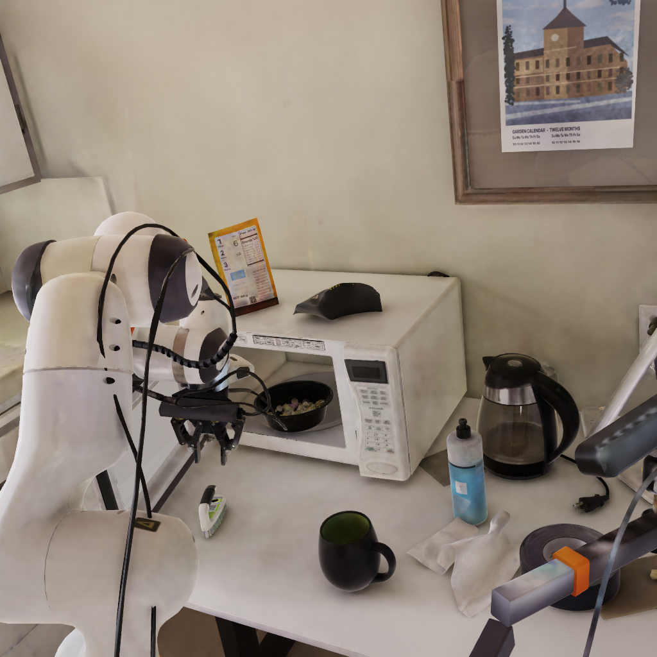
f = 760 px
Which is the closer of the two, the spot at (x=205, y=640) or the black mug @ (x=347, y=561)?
The black mug @ (x=347, y=561), it seems.
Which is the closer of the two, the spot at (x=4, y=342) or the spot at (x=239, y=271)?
The spot at (x=239, y=271), it seems.
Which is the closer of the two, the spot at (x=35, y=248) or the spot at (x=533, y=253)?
The spot at (x=35, y=248), it seems.
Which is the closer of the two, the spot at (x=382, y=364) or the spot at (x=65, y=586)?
The spot at (x=65, y=586), it seems.
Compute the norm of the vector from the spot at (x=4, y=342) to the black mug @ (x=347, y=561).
Close to 1.24 m.
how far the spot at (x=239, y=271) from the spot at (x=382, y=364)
Straight line: 0.42 m.
